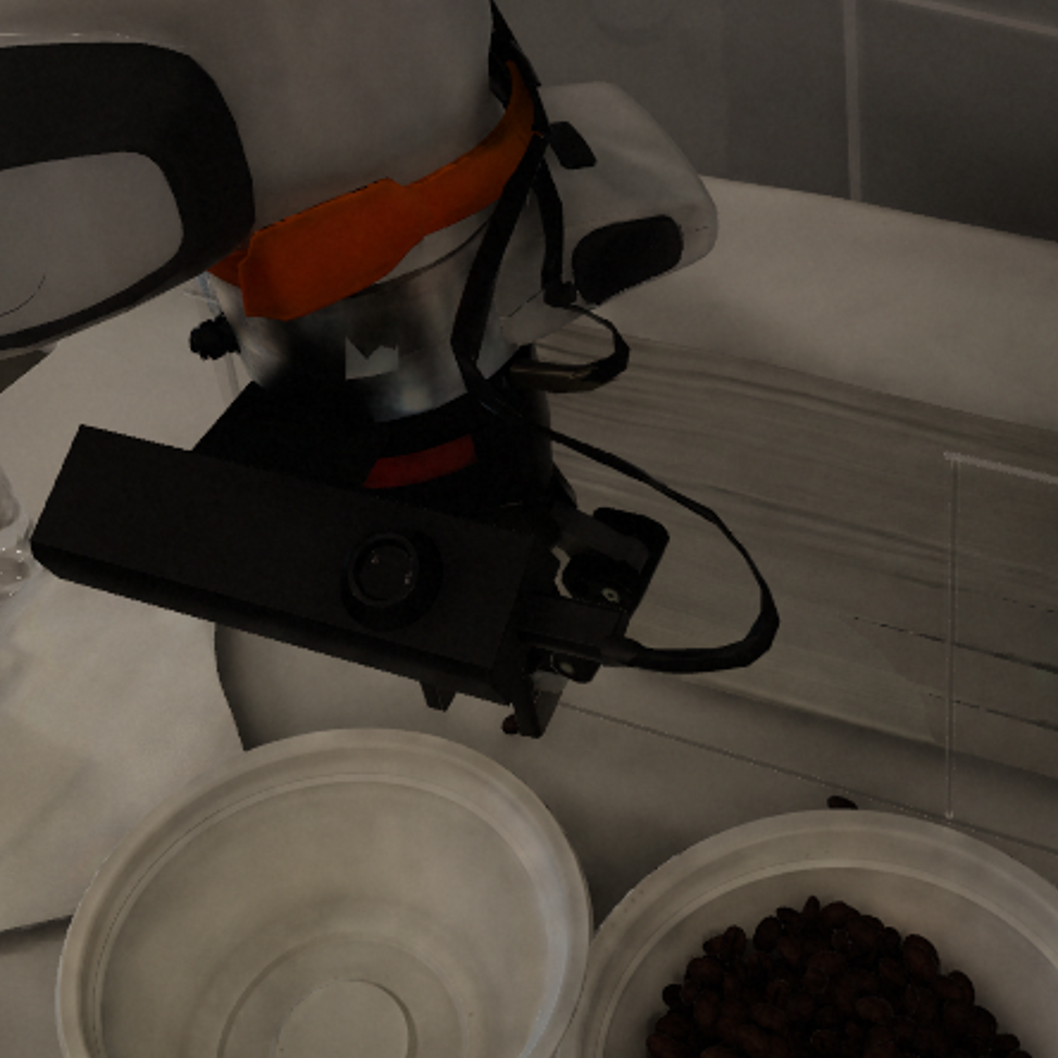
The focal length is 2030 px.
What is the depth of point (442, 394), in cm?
51.7
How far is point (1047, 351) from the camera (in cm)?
57.0
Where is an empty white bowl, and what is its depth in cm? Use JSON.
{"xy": [270, 959], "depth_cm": 63.6}
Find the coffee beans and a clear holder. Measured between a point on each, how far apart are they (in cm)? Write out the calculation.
Coffee beans: pixel (825, 971), depth ≈ 56.8 cm
Clear holder: pixel (1049, 589), depth ≈ 56.1 cm
Gap in the image plane ≈ 12.4 cm
Depth gap = 56.8 − 56.1 = 0.7 cm
Distance = √(gap in the image plane² + depth gap²) = √(12.4² + 0.7²) = 12.4 cm
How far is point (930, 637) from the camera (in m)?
0.63
